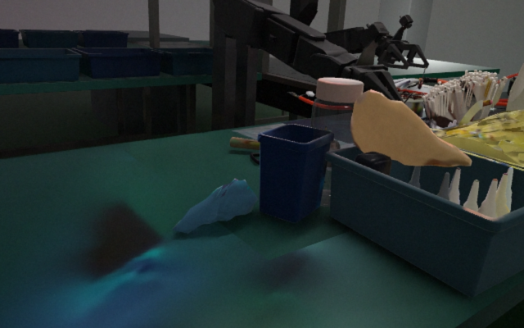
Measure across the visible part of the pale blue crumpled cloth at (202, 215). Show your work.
Physical size ≈ 10.8 cm
Opposite edges: (176, 230), (252, 190)
Size in the image = √((252 - 176)² + (230 - 190)²) = 86 px
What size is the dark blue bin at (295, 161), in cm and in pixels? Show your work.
Physical size ≈ 13.9 cm
Opposite edges: (279, 218), (298, 124)
Size in the image = √((298 - 279)² + (218 - 124)²) = 96 px
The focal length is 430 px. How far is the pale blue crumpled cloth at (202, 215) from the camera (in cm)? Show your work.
Distance from the camera = focal length · physical size / size in the image = 430 · 10.8 / 86 = 54.0 cm
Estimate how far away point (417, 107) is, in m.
1.137
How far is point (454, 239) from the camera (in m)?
0.438
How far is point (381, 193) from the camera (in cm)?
50.9
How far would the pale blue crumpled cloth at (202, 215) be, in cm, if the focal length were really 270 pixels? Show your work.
Distance from the camera = focal length · physical size / size in the image = 270 · 10.8 / 86 = 33.9 cm
